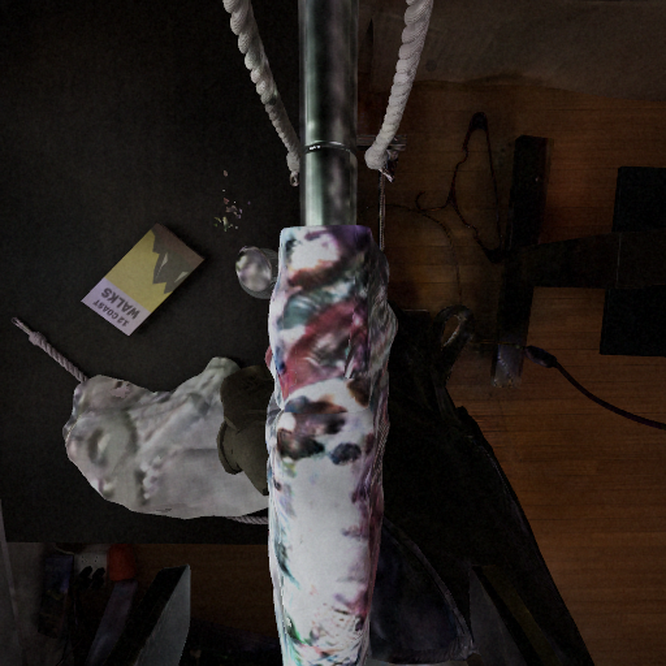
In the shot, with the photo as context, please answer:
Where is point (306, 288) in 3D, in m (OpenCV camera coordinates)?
(-0.009, -0.016, 0.115)

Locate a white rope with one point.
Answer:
(245, 20)

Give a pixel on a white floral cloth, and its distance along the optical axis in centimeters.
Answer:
[332, 471], 12.5 centimeters

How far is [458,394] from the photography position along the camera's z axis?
1.027 m

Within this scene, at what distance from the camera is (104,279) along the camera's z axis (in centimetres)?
50.7

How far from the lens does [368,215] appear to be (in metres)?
0.950

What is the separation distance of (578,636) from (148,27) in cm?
89.6

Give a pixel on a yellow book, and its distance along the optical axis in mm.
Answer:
(128,307), 513 mm

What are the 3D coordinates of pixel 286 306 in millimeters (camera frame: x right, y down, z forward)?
(-17, -10, 117)

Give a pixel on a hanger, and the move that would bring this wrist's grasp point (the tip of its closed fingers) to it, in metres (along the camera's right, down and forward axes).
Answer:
(476, 122), offset (0.402, -0.658, 0.814)

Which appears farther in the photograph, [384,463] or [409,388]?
[409,388]

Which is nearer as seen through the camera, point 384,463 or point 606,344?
point 384,463

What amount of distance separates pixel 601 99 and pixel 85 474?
1477mm

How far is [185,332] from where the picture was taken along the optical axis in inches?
21.25

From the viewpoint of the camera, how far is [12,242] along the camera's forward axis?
51.9 cm

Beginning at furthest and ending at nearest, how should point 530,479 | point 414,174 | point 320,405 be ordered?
point 530,479 → point 414,174 → point 320,405

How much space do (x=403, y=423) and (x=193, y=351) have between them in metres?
0.401

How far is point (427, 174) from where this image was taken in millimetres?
934

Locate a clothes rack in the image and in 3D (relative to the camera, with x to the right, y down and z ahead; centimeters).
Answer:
(328,64), at (-0.1, -8.8, 10.6)

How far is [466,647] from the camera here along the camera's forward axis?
0.247 m

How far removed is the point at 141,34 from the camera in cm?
47.7

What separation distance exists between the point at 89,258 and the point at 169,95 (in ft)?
0.917
